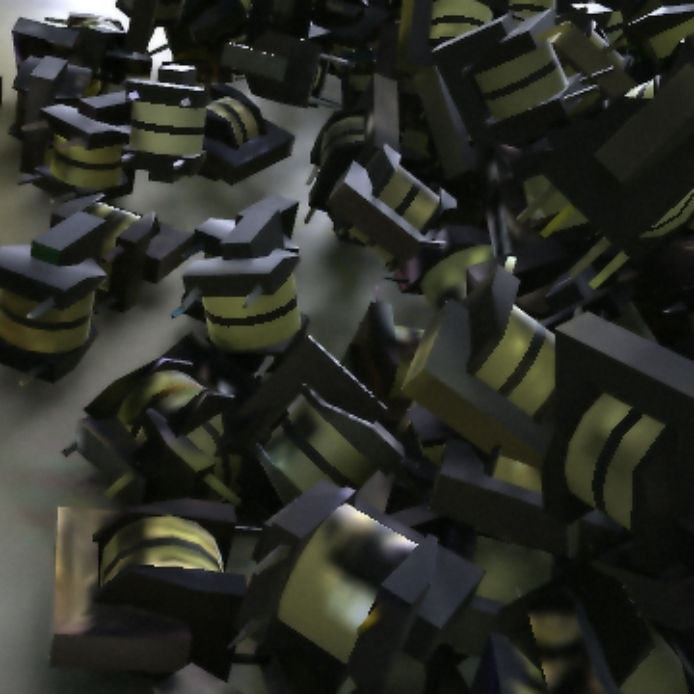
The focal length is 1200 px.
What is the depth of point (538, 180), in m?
0.133
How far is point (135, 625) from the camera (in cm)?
9.1
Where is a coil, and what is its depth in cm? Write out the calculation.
Pixel: (54, 268)
Opposite edges: (21, 387), (45, 231)
Apparent size = sqrt((45 - 21)^2 + (387 - 231)^2) = 158 px
True size: about 1.7 cm
Depth = focal length * true size / apparent size = 1200 * 1.7 / 158 = 12.9 cm
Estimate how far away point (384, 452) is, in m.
0.111
